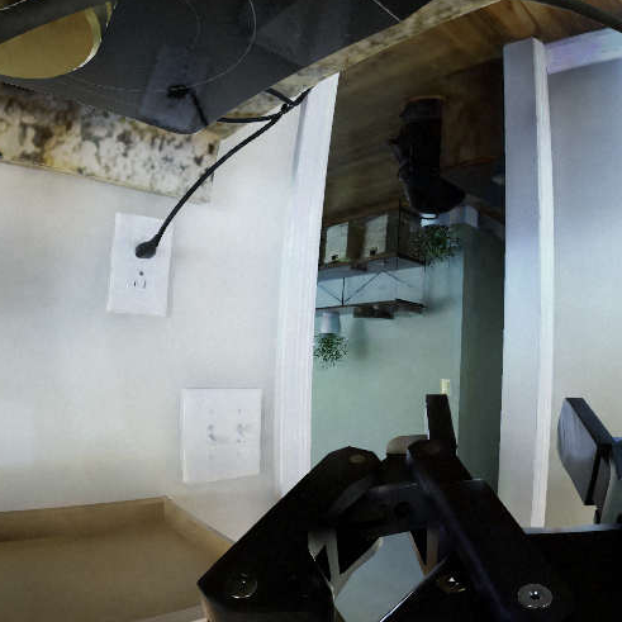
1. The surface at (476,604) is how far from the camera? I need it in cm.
Roughly 6.5 cm from the viewpoint.
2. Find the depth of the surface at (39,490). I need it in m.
0.478 m, roughly.
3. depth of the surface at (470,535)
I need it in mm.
It's 74 mm away.
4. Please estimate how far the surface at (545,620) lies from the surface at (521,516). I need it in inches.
~56.3 in
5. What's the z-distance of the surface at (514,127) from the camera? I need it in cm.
142.3 cm.
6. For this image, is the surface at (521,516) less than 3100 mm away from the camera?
yes
